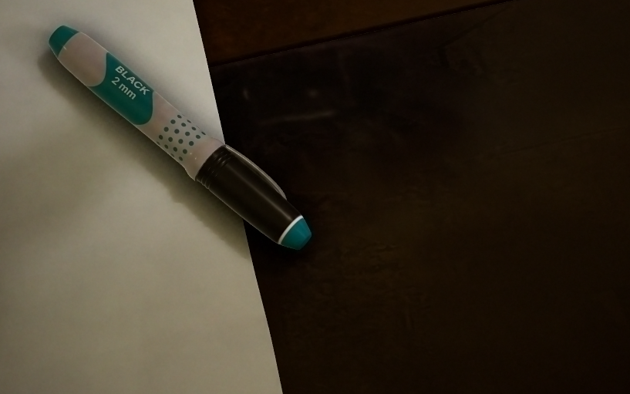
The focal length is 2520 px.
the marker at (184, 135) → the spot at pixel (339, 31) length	9 cm.
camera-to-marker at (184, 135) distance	104 cm.
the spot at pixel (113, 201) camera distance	105 cm.
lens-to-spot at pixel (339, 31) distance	107 cm.
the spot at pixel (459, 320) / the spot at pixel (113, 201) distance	15 cm.
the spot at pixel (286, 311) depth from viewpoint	104 cm.
